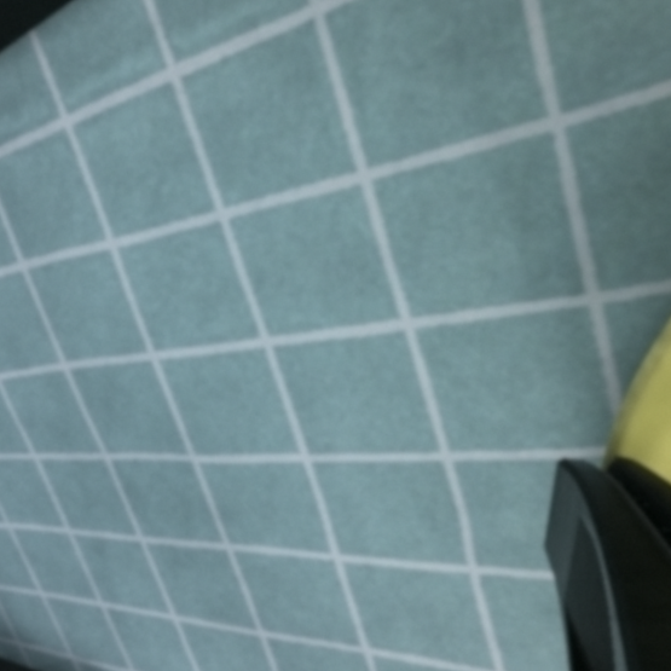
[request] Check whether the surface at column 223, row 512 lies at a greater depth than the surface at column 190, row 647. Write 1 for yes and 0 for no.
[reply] 0
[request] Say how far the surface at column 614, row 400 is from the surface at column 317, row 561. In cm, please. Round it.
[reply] 12 cm.
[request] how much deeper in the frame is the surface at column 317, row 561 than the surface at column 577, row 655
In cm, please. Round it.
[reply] 12 cm.
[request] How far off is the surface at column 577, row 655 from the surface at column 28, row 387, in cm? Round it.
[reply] 24 cm.
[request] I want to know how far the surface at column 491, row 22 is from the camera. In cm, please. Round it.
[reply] 13 cm.
